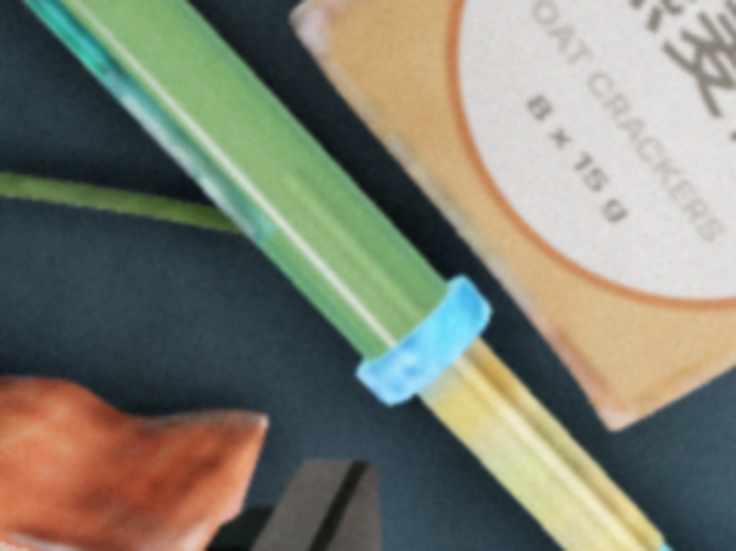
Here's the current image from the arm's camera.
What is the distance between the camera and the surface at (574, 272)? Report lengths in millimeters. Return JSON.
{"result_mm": 265}
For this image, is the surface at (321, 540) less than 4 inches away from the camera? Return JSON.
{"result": false}
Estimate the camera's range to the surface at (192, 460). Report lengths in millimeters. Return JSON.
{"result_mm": 309}
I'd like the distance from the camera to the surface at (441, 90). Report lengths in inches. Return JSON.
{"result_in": 10.3}
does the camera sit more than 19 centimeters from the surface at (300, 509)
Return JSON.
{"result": false}
